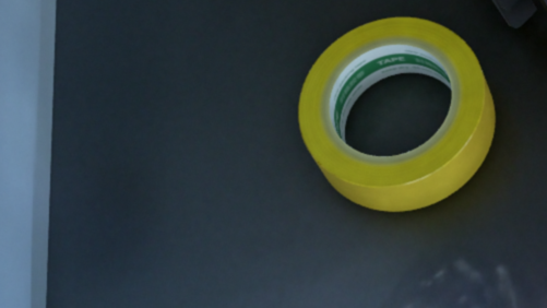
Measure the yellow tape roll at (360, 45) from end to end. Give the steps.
Real size ≈ 12.3 cm
Endpoints: (354, 28), (440, 200)
Apparent size = √((440 − 354)² + (200 − 28)²) = 192 px
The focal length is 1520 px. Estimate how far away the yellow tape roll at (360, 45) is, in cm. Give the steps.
Distance = focal length × real size ÷ apparent size = 1520 × 12.3 ÷ 192 = 97.4 cm
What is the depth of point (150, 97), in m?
1.022
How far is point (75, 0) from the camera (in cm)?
107.7
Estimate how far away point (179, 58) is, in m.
1.031
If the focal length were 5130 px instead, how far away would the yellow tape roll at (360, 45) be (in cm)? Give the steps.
Distance = focal length × real size ÷ apparent size = 5130 × 12.3 ÷ 192 = 328.6 cm
